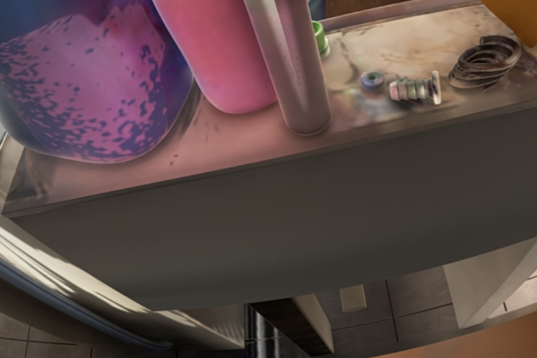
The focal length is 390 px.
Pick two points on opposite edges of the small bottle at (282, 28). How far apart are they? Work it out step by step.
True size ≈ 3.1 cm
Endpoints: (256, 36), (311, 20)
Size in pixels = √((311 − 256)² + (36 − 20)²) = 57 px
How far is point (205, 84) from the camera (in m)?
0.273
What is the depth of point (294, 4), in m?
0.189
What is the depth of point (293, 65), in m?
0.215
